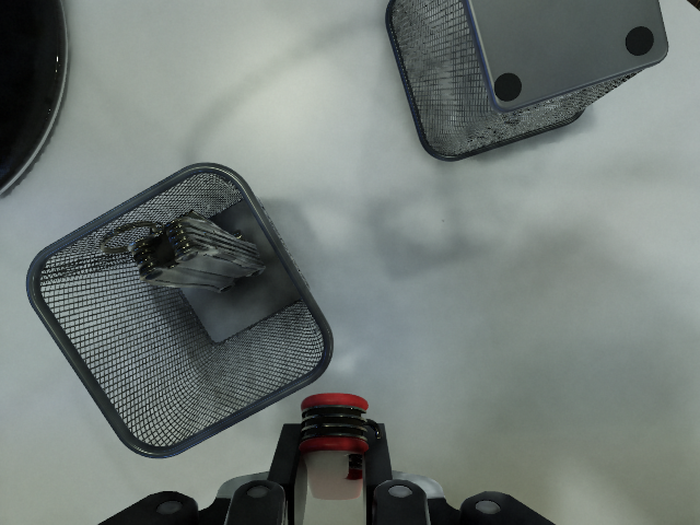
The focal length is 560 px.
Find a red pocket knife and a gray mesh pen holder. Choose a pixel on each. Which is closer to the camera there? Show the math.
Red pocket knife: at (338, 422), depth ≈ 15.0 cm
Gray mesh pen holder: at (207, 304), depth ≈ 33.0 cm
Comparison: 15.0 < 33.0
Answer: red pocket knife
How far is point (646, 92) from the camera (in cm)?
31.5
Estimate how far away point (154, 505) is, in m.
0.120
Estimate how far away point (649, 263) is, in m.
0.330
